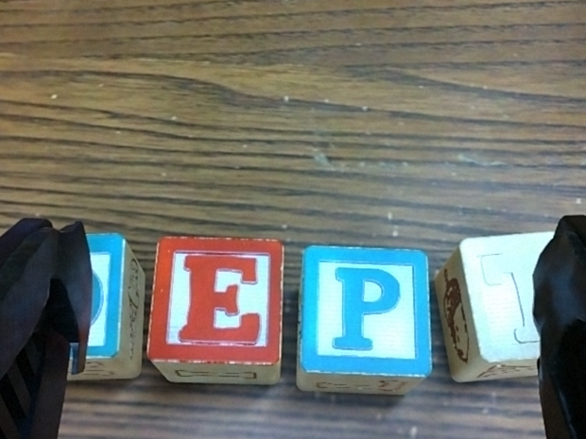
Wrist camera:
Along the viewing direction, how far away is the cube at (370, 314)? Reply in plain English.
Its depth is about 0.165 meters.
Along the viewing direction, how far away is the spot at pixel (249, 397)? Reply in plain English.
Its depth is about 0.187 meters.
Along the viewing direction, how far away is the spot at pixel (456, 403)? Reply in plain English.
Its depth is about 0.187 meters.
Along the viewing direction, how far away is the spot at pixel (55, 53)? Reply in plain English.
Its depth is about 0.223 meters.
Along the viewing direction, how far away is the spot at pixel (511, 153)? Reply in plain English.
Its depth is about 0.215 meters.
